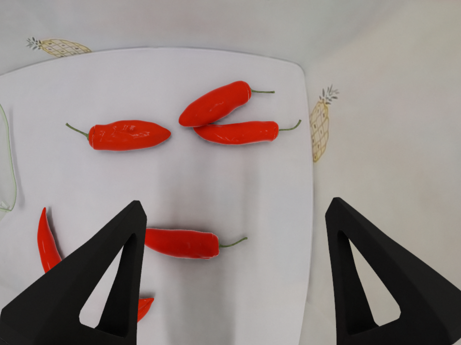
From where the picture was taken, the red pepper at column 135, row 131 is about 27.3 cm away.
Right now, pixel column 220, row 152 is 24.2 cm from the gripper tips.
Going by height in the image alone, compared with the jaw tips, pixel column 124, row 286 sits lower.
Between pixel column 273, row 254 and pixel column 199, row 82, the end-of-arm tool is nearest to pixel column 273, row 254.
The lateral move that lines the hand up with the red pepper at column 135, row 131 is 13.6 cm to the left.
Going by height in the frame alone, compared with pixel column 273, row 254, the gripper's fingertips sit higher.
